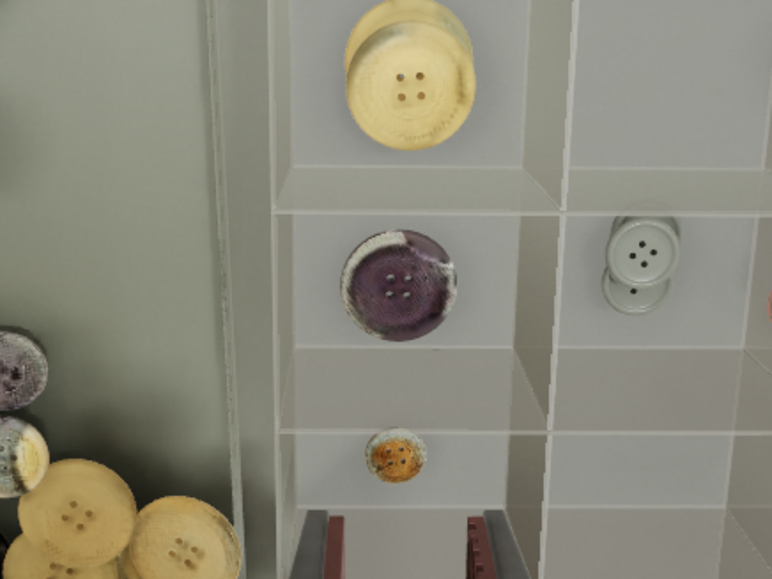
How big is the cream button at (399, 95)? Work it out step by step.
Real size ~ 2.9 cm
Opposite edges: (364, 131), (456, 39)
Apparent size = sqrt((456 - 364)**2 + (131 - 39)**2) = 130 px
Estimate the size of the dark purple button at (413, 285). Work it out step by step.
Real size ~ 2.8 cm
Opposite edges: (340, 285), (456, 285)
Apparent size = 456 - 340 = 116 px
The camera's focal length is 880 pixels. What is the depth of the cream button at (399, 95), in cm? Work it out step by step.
Distance from the camera = focal length * real size / apparent size = 880 * 2.9 / 130 = 19.6 cm
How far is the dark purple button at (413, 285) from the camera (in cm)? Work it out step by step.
Distance from the camera = focal length * real size / apparent size = 880 * 2.8 / 116 = 21.2 cm
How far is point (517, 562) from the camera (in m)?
0.151
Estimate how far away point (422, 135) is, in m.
0.205
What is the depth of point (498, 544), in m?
0.156
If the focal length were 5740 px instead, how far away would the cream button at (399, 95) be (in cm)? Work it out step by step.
Distance from the camera = focal length * real size / apparent size = 5740 * 2.9 / 130 = 128.0 cm
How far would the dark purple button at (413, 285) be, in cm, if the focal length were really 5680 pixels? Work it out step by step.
Distance from the camera = focal length * real size / apparent size = 5680 * 2.8 / 116 = 137.1 cm
